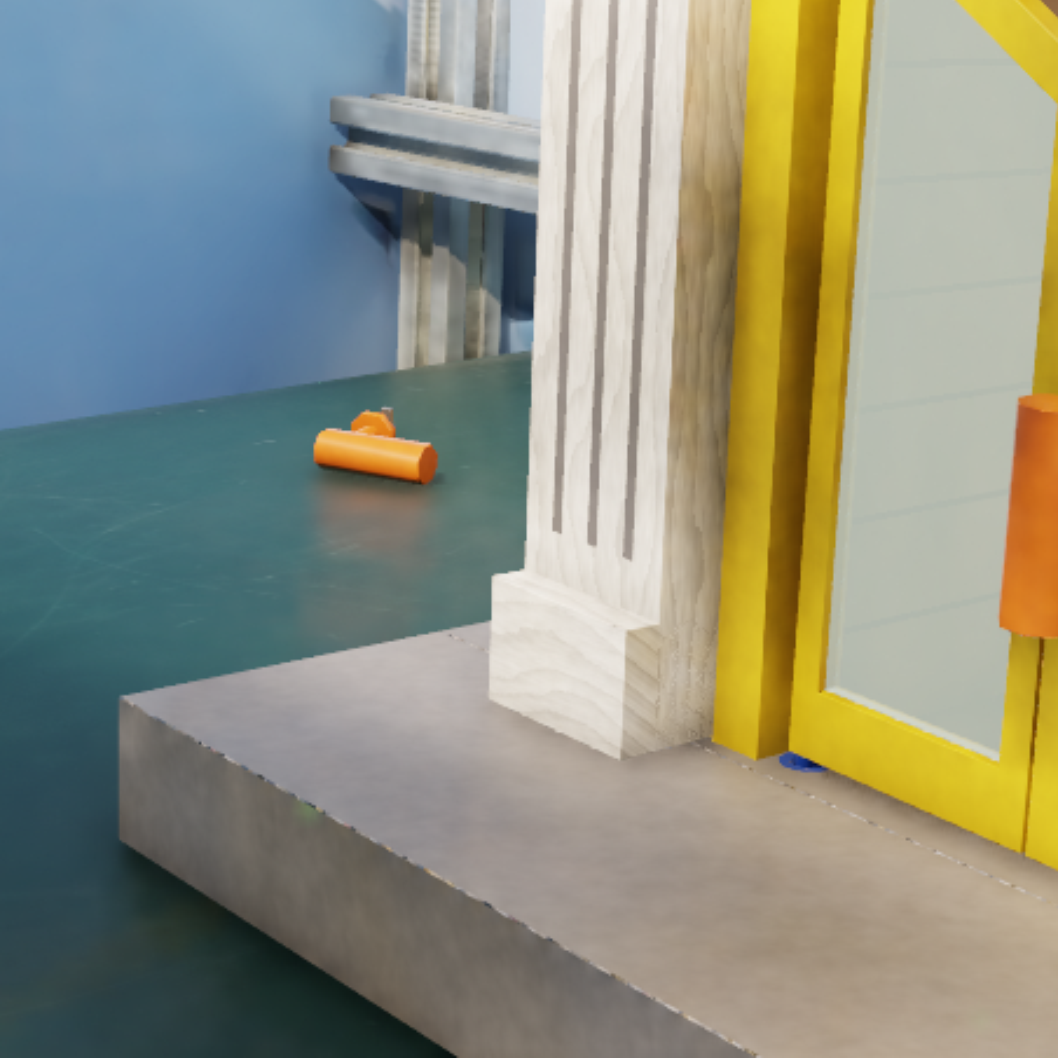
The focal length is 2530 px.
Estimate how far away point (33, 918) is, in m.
0.465
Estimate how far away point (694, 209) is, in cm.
46.3
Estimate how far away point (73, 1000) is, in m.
0.435
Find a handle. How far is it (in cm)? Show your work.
Position in the image: (396, 459)
Edges: (320, 433), (434, 451)
Size in the image = √((434 - 320)² + (451 - 433)²) = 115 px
True size ≈ 3.8 cm
Depth = focal length × true size / size in the image = 2530 × 3.8 / 115 = 83.6 cm
